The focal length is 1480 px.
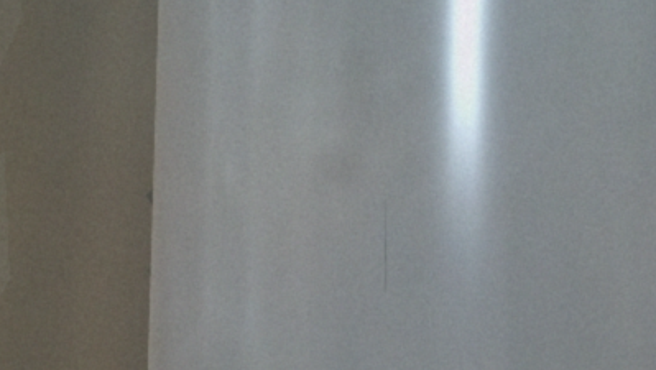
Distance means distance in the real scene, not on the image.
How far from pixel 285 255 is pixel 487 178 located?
1.2 cm

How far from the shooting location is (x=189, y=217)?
0.08 meters

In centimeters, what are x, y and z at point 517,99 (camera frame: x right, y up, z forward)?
(0.9, 0.4, 7.4)

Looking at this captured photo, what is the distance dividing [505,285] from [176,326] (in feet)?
0.07

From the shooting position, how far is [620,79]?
0.07m

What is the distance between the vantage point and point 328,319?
7.5 centimetres

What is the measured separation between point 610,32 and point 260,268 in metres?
0.02

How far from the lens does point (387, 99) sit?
0.247ft

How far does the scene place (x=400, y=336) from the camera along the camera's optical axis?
74 mm

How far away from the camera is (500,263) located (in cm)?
7.3

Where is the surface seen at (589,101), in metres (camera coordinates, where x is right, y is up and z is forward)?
(0.013, 0.004, 0.074)

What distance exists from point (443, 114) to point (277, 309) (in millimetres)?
13

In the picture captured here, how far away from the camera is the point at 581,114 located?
2.90 inches

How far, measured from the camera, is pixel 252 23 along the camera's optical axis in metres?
0.08

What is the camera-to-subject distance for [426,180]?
0.07 m

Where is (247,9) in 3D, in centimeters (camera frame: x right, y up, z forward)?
(-0.4, 1.0, 8.1)

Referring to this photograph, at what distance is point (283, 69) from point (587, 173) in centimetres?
1.7
